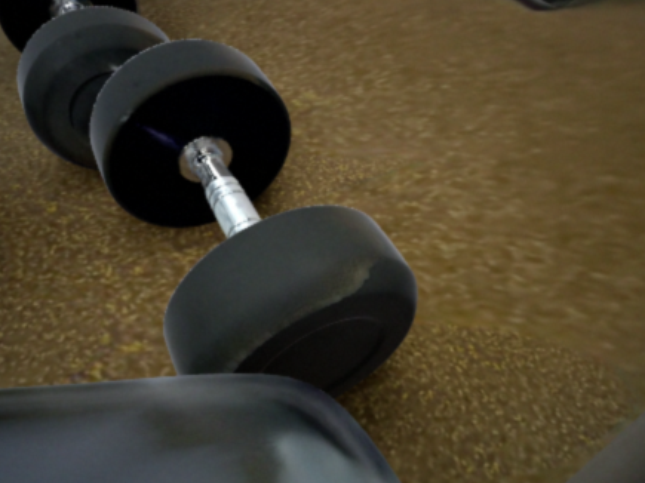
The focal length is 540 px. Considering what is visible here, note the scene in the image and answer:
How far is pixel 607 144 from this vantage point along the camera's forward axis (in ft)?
2.235

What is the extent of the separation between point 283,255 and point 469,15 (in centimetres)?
74.0

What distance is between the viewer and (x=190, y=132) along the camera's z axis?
435 millimetres

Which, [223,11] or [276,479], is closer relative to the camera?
[276,479]

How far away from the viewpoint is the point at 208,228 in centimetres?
51.7

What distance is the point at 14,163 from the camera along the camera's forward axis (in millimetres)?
547

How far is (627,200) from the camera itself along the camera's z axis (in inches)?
24.12

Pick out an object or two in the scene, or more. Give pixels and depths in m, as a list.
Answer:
- large black dumbbell (177, 117): 0.419 m

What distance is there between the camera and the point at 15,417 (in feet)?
0.398

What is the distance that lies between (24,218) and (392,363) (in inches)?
14.30

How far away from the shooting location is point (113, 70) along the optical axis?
0.468 meters

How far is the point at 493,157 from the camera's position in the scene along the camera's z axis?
638mm

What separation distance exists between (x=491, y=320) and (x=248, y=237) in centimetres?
27.3

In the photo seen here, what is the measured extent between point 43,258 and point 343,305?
12.34 inches

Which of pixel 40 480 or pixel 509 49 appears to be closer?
pixel 40 480

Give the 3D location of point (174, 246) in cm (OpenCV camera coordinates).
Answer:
(-13.8, 0.5, 49.8)

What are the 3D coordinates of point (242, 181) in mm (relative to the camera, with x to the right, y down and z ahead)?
(-75, -56, 502)

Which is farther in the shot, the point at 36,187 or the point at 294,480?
the point at 36,187
